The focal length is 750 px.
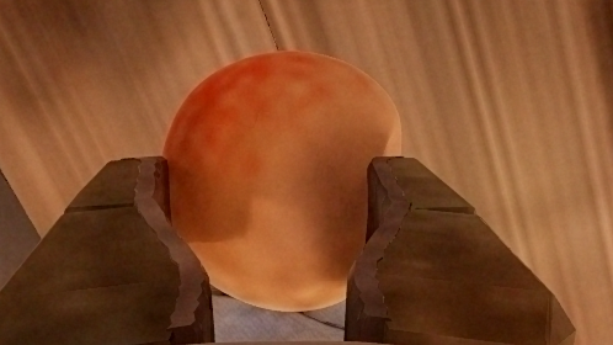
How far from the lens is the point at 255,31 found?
332 mm

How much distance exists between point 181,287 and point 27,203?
0.927ft

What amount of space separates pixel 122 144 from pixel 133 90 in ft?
0.091

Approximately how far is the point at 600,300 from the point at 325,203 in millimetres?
285

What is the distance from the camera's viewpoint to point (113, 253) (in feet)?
0.388

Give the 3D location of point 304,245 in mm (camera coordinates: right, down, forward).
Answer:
(0, 16, 168)

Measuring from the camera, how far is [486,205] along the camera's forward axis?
0.373 m

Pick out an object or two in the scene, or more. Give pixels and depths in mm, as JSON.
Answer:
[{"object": "round fruit", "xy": [262, 148], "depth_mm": 166}]

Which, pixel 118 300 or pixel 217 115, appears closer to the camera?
pixel 118 300

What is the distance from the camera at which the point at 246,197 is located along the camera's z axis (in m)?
0.166

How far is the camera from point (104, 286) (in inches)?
4.21

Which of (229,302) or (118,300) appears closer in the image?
(118,300)

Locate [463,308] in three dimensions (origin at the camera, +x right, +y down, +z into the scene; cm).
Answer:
(2.2, 1.9, 10.6)

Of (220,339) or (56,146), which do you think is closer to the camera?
(56,146)

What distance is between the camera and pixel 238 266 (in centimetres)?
17.4

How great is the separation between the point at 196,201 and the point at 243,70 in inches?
1.33

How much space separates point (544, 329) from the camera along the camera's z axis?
0.101m

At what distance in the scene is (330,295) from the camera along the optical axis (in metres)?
0.181
